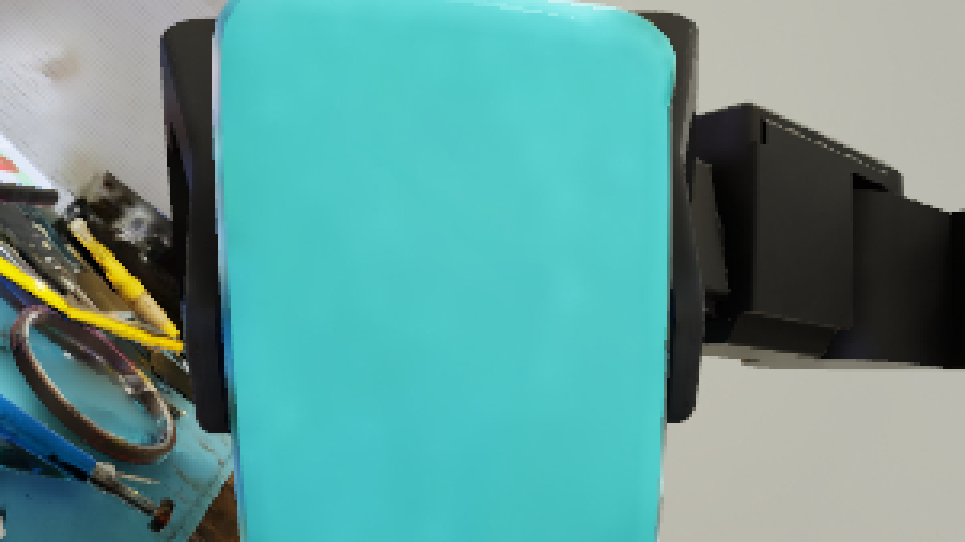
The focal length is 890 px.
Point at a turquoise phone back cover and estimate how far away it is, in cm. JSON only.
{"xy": [405, 380], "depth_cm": 8.7}
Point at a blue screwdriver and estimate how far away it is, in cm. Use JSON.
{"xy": [8, 415], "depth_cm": 26.6}
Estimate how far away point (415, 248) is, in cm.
8.6
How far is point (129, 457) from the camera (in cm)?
33.9
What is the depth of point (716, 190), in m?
0.370
